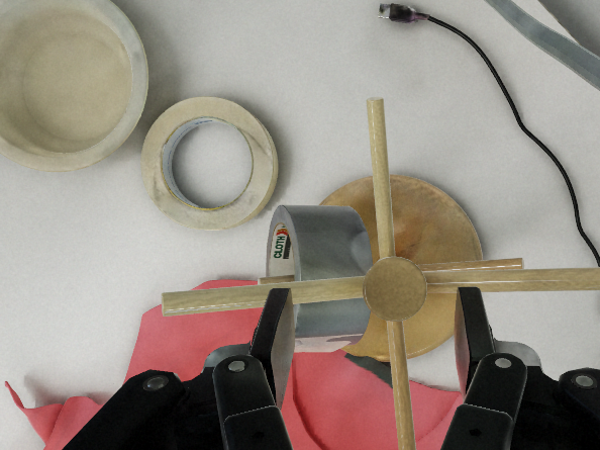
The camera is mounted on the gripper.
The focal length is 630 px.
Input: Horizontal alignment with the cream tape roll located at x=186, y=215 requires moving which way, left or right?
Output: Left
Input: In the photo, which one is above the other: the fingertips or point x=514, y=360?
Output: The fingertips
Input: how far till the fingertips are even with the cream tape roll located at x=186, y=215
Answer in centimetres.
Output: 33 cm
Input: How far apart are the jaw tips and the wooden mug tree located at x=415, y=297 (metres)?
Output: 0.02 m
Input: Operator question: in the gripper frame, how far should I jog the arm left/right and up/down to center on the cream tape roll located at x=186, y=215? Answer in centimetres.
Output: 17 cm left, then 11 cm down
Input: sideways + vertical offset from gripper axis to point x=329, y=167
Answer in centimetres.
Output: 5 cm left, then 8 cm down
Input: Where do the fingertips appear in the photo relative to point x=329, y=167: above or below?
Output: Below
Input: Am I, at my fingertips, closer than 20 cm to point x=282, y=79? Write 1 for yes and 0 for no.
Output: 0
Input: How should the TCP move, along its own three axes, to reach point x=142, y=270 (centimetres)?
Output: 22 cm left, then 17 cm down, then 33 cm forward
